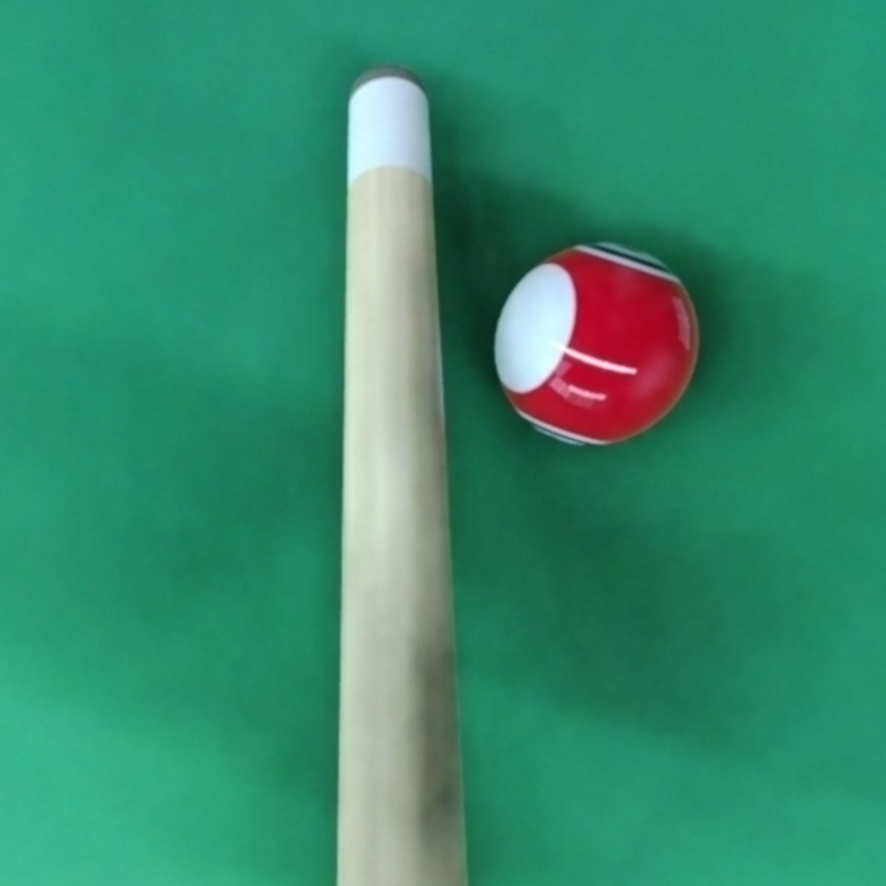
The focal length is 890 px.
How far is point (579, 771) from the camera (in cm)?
11.9
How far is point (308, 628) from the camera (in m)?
0.121
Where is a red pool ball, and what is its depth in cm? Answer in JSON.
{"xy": [605, 330], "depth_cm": 10.1}
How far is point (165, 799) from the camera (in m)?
0.118
